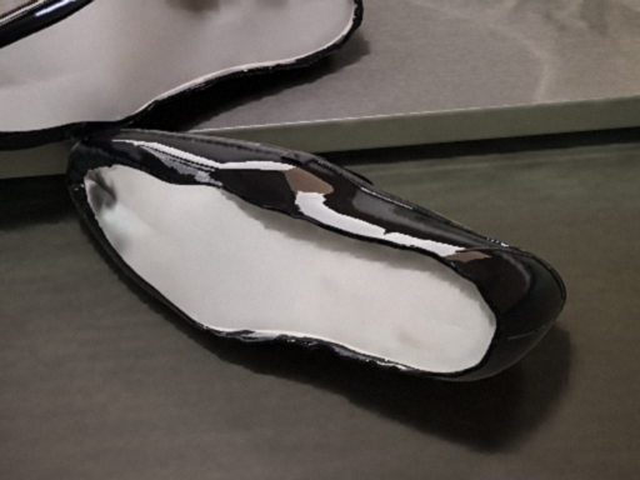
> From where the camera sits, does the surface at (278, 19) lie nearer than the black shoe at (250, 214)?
no
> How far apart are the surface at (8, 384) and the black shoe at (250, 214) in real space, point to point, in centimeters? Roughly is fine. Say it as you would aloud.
fifteen centimetres
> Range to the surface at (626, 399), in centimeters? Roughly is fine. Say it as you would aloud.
seventy-three centimetres
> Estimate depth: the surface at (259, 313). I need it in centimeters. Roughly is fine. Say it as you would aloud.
seventy-three centimetres
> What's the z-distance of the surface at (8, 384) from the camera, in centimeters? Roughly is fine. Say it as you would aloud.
seventy-four centimetres
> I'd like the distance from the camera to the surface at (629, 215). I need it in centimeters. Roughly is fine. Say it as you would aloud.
eighty-two centimetres
